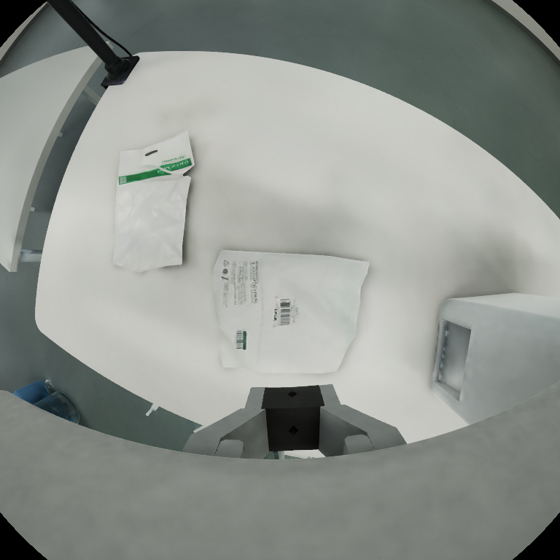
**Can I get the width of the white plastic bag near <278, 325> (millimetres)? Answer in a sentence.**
The true width of the white plastic bag near <278, 325> is 183 millimeters.

